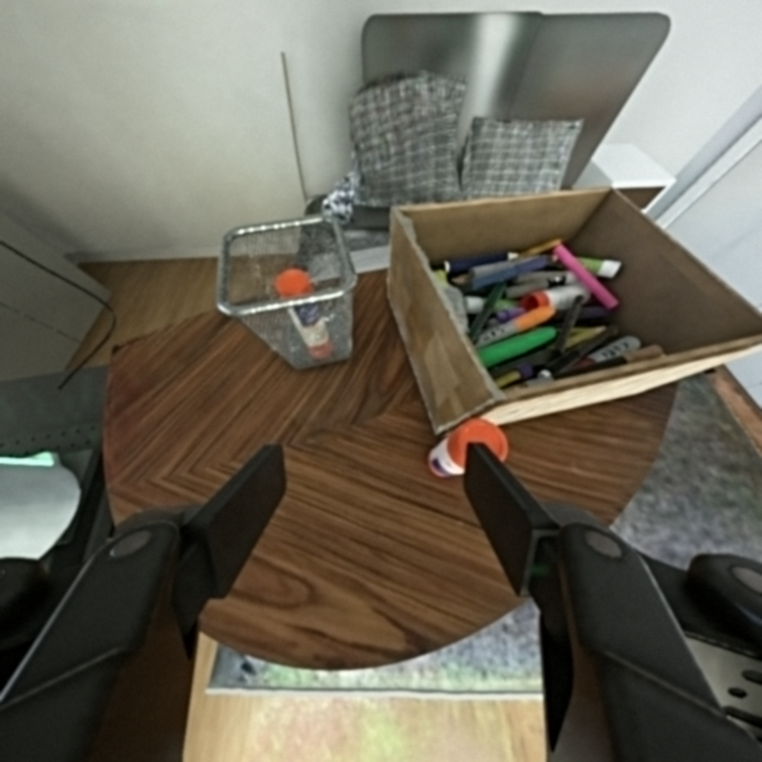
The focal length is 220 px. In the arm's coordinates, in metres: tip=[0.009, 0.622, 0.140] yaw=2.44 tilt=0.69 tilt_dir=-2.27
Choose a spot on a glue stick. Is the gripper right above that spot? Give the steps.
Glue stick: pixel (441, 458)
Where the gripper would land: (378, 472)
Offset right in the image ≈ 0.047 m
Offset up in the image ≈ 0.006 m
Image right, in the arm's axes = (cos(yaw), sin(yaw)) = (cos(2.44), sin(2.44)) = (-0.764, 0.645)
Image up, in the arm's axes = (-sin(yaw), cos(yaw)) = (-0.645, -0.764)
Move = offset right * image right + offset up * image up = 0.047 * (-0.764, 0.645) + 0.006 * (-0.645, -0.764) = (-0.040, 0.026) m
Target = tip + move = (0.009, 0.622) + (-0.040, 0.026) = (-0.031, 0.648) m
Distance to move = sqrt((-0.040)^2 + 0.026^2) = 0.048 m
Lined up (within 0.02 m)? 0.048 >= 0.02, so no
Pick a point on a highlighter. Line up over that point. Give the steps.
Highlighter: pixel (506, 351)
Where the gripper would land: (378, 472)
Offset right in the image ≈ 0.111 m
Offset up in the image ≈ 0.093 m
Image right, in the arm's axes = (cos(yaw), sin(yaw)) = (cos(2.44), sin(2.44)) = (-0.764, 0.645)
Image up, in the arm's axes = (-sin(yaw), cos(yaw)) = (-0.645, -0.764)
Move = offset right * image right + offset up * image up = 0.111 * (-0.764, 0.645) + 0.093 * (-0.645, -0.764) = (-0.145, 0.001) m
Target = tip + move = (0.009, 0.622) + (-0.145, 0.001) = (-0.136, 0.623) m
Distance to move = sqrt((-0.145)^2 + 0.001^2) = 0.145 m
Lined up to begin with (within 0.02 m)? 0.145 >= 0.02, so no
